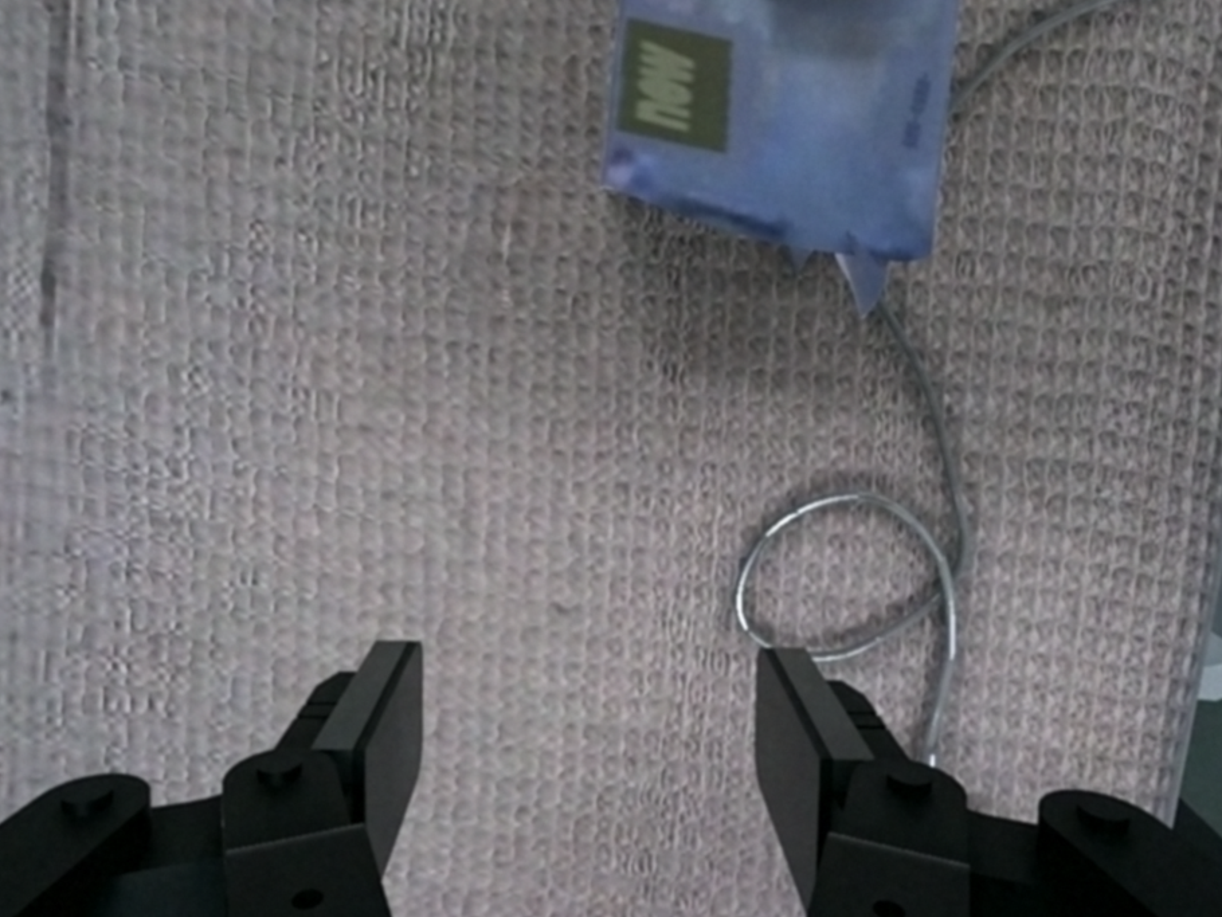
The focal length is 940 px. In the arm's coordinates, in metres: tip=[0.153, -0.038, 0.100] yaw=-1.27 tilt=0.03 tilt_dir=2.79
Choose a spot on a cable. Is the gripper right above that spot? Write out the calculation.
Cable: at (935, 411)
Going straight down, the gripper lands at: (597, 449)
Offset right in the picture ≈ 0.118 m
Offset up in the picture ≈ 0.017 m
Picture right, in the arm's axes = (cos(yaw), sin(yaw)) = (cos(-1.27), sin(-1.27)) = (0.296, -0.955)
Picture up, in the arm's axes = (-sin(yaw), cos(yaw)) = (0.955, 0.296)
Move = offset right * picture right + offset up * picture up = 0.118 * (0.296, -0.955) + 0.017 * (0.955, 0.296) = (0.051, -0.108) m
Goal = tip + move = (0.153, -0.038) + (0.051, -0.108) = (0.204, -0.146) m
Distance to move = sqrt(0.051^2 + (-0.108)^2) = 0.119 m
Lined up (within 0.02 m)? 0.119 >= 0.02, so no
